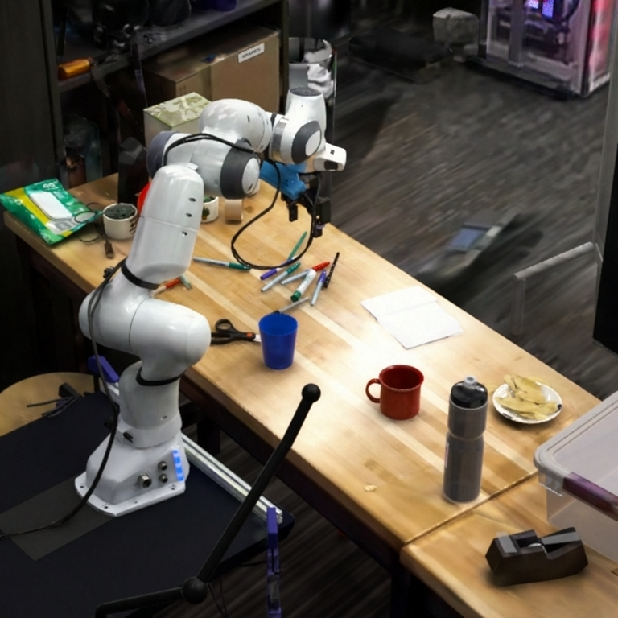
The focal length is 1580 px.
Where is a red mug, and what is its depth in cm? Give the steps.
Pixel: (398, 401)
Opposite edges: (365, 387), (420, 395)
Size in the image = sqrt((420 - 365)^2 + (395 - 387)^2) = 56 px
Actual size: about 11.1 cm
Distance = focal length * actual size / size in the image = 1580 * 11.1 / 56 = 313.2 cm
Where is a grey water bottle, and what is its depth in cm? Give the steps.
Pixel: (467, 449)
Opposite edges: (445, 447), (483, 451)
Size in the image = sqrt((483 - 445)^2 + (451 - 447)^2) = 38 px
Actual size: about 7.0 cm
Distance = focal length * actual size / size in the image = 1580 * 7.0 / 38 = 291.1 cm
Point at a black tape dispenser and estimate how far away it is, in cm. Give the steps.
Pixel: (507, 562)
Opposite edges: (487, 561), (584, 548)
Size in the image = sqrt((584 - 487)^2 + (561 - 548)^2) = 98 px
Actual size: about 17.0 cm
Distance = focal length * actual size / size in the image = 1580 * 17.0 / 98 = 274.1 cm
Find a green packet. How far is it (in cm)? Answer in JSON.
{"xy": [52, 218], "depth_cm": 373.8}
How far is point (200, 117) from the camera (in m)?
3.000
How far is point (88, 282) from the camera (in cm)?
357.3
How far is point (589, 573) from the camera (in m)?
2.787
